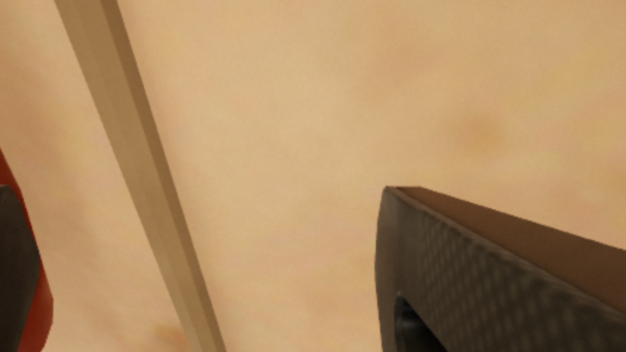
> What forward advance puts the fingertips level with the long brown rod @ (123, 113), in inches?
1.1 inches ahead.
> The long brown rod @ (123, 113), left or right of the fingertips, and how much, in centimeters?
For the long brown rod @ (123, 113): 1.6 centimeters left.
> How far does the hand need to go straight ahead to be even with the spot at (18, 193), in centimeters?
That'd be 4.2 centimeters.
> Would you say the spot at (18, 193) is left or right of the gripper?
Left.
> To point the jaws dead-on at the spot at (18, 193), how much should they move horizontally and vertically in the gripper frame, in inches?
The alignment correction needed for the spot at (18, 193) in the gripper's frame is 1.7 inches left and 0.7 inches down.
